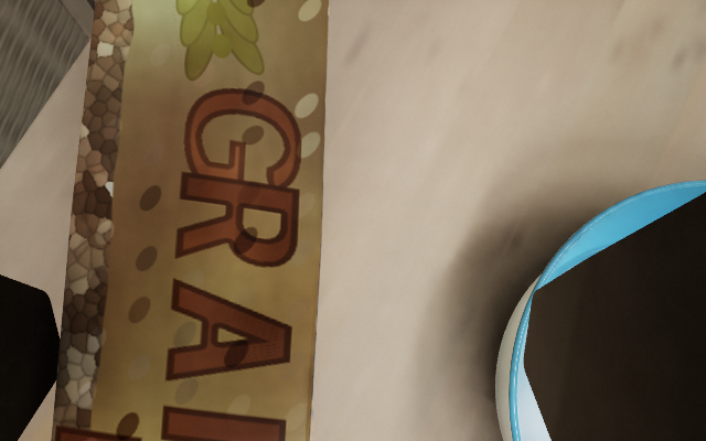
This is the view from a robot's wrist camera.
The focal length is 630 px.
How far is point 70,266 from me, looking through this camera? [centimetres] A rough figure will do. It's 8 centimetres away.
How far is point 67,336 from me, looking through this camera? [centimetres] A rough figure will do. It's 8 centimetres away.
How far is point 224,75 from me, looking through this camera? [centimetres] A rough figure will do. It's 8 centimetres away.
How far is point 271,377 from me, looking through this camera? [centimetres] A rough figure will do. It's 8 centimetres away.
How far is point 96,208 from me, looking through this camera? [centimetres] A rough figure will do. It's 8 centimetres away.
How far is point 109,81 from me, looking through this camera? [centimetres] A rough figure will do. It's 8 centimetres away.
